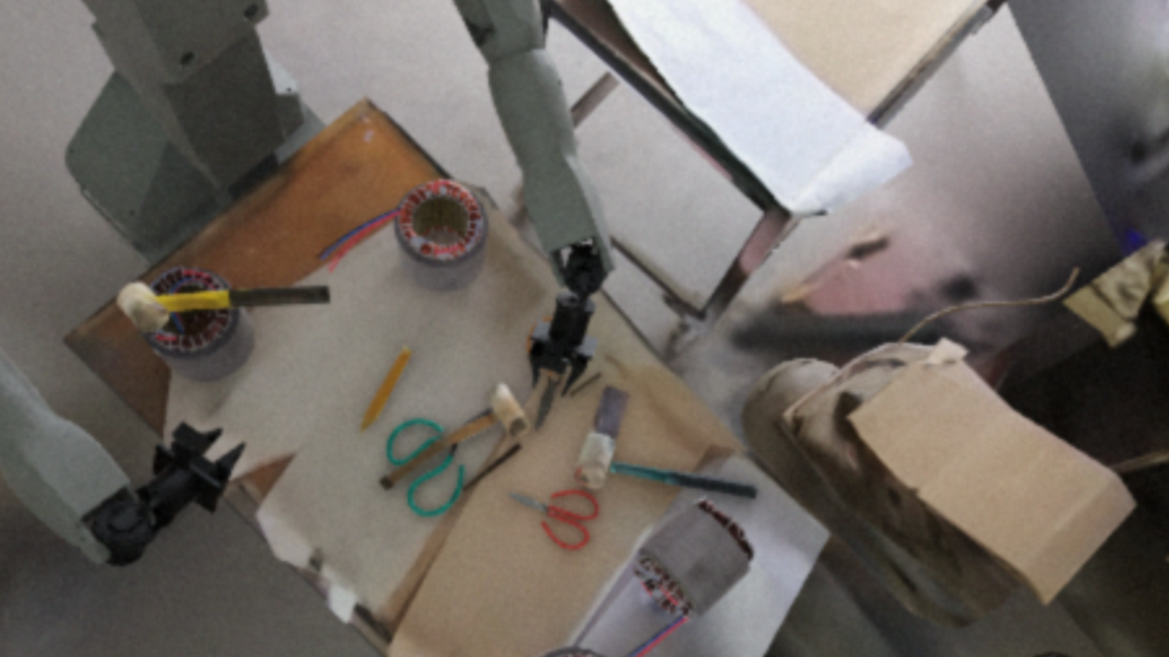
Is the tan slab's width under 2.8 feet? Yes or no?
Yes
